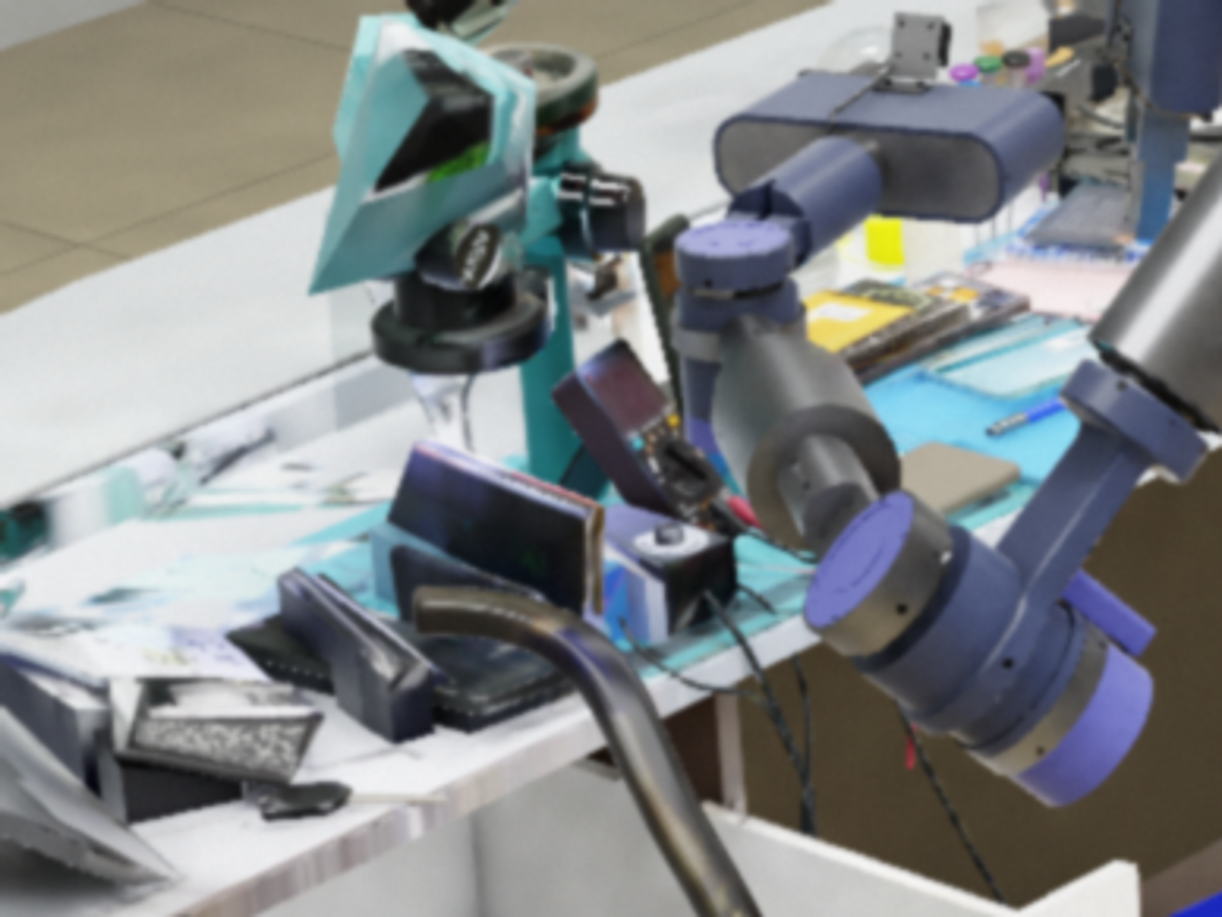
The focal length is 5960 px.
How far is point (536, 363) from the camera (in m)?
3.327
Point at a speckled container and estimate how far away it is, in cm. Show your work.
Position in the image: (190, 738)
Opposite edges: (110, 710), (314, 739)
Apparent size = √((314 − 110)² + (739 − 710)²) = 206 px
Real size ≈ 10.7 cm
Distance from the camera = focal length × real size / apparent size = 5960 × 10.7 / 206 = 309.6 cm
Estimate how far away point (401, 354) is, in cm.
313.7
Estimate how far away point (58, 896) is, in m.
2.921
